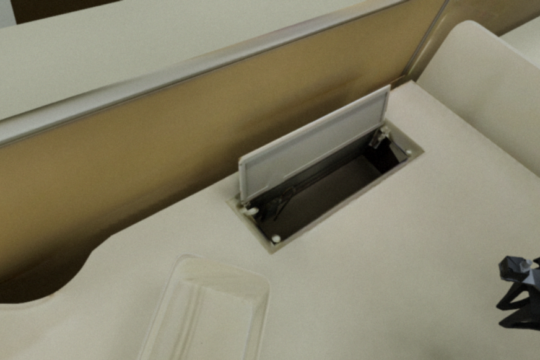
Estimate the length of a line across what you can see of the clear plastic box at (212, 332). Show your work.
True size: about 15.7 cm
Edges: (150, 320), (261, 342)
Apparent size = sqrt((261 - 150)^2 + (342 - 320)^2) = 113 px
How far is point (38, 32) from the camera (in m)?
1.015
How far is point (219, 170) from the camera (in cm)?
89.7
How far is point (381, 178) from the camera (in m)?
0.910
